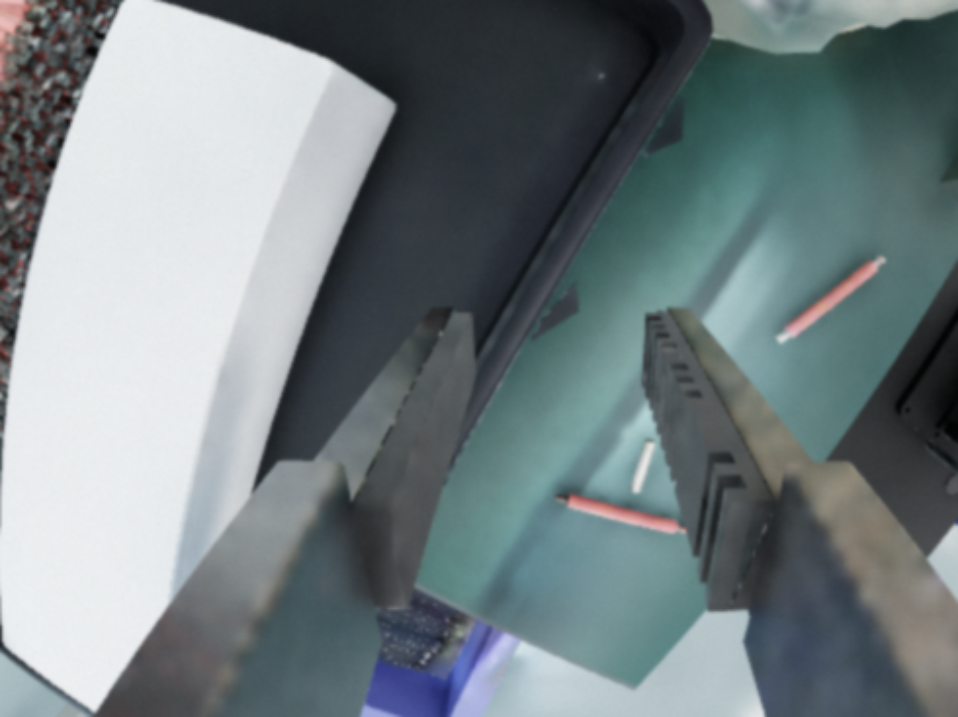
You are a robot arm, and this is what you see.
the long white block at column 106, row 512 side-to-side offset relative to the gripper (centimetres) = 12.3 to the left
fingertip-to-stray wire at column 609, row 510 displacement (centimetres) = 2.0 to the right, 10.0 down and 10.0 forward
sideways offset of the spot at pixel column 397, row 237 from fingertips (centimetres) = 4.6 to the left
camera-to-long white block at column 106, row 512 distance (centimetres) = 14.0
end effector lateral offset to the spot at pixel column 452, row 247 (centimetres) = 3.0 to the left
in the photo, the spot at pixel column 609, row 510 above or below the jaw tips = below
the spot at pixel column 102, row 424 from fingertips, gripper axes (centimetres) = 11.5 to the left, 2.6 down and 2.1 forward
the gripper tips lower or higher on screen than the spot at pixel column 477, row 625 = higher
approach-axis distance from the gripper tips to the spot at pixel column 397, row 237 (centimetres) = 8.1
